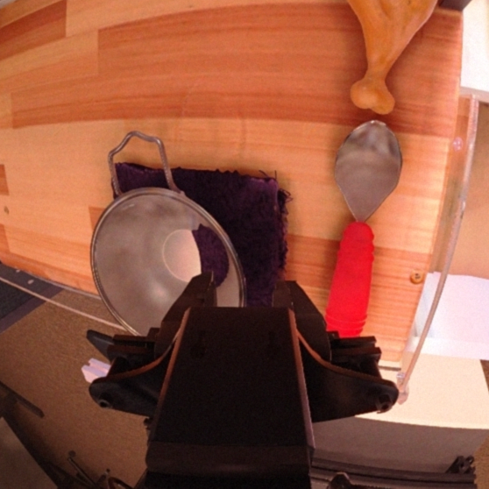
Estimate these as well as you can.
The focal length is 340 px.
### What's the depth of the round silver container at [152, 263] in this frame (cm)? Tell me briefly.
Its depth is about 20.5 cm.

### Looking at the fingertips, which is closer: the spoon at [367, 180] or pixel [374, 67]? Tell me briefly.
Closer one's the spoon.

### in gripper frame, up/down to pixel [420, 468] (cm)? Tell me briefly.
Move 25.9 cm down.

### how far is the round silver container off the gripper centerline, left or right (cm)? Tell me briefly.
From here, 6.0 cm left.

### Where is pixel [28, 182] left-right relative to the gripper fingers, and how far (cm)? Tell me briefly.
18.0 cm left, approximately.

### Depth of pixel [28, 182] from the viewer (cm)? Tell me briefly.
I'd estimate 23.4 cm.

### Distance the end effector must still advance to draw level with pixel [420, 468] (cm)? Tell me briefly.
About 3.8 cm.

### How big is the sideways gap from the hand to pixel [420, 468], and which way (cm)? Tell me briefly.
Probably 18.6 cm right.

